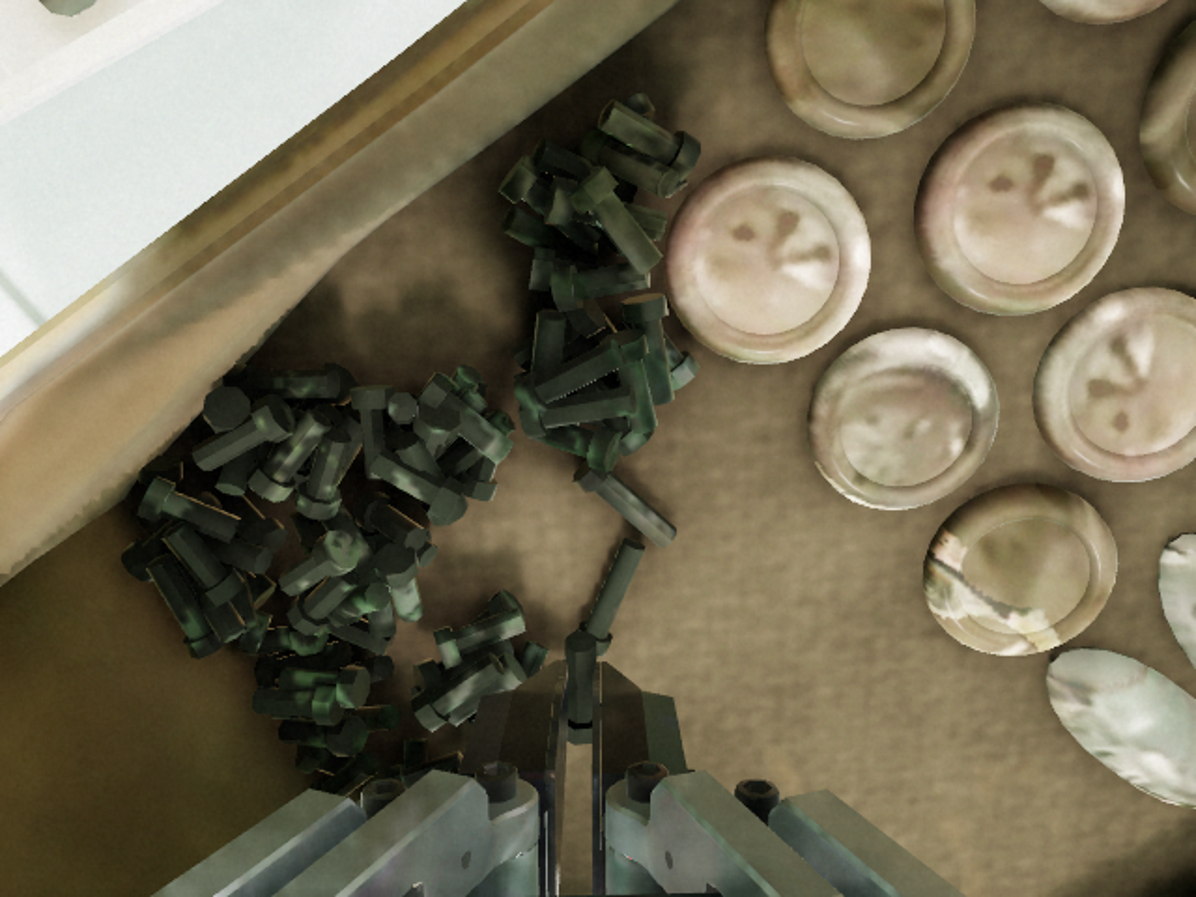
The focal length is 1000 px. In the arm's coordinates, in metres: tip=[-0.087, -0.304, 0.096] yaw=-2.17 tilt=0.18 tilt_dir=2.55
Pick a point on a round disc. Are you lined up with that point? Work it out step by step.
Round disc: at (892, 393)
Where the gripper would land: (584, 562)
Error right in the image ~ 0.067 m
Error up in the image ~ 0.043 m
Image right, in the arm's axes = (cos(yaw), sin(yaw)) = (cos(-2.17), sin(-2.17)) = (-0.564, -0.826)
Image up, in the arm's axes = (-sin(yaw), cos(yaw)) = (0.826, -0.564)
Move = error right * image right + error up * image up = 0.067 * (-0.564, -0.826) + 0.043 * (0.826, -0.564) = (-0.002, -0.080) m
Goal = tip + move = (-0.087, -0.304) + (-0.002, -0.080) = (-0.089, -0.384) m
Length of the move = sqrt((-0.002)**2 + (-0.080)**2) = 0.080 m
Lined up (within 0.02 m)? 0.080 >= 0.02, so no
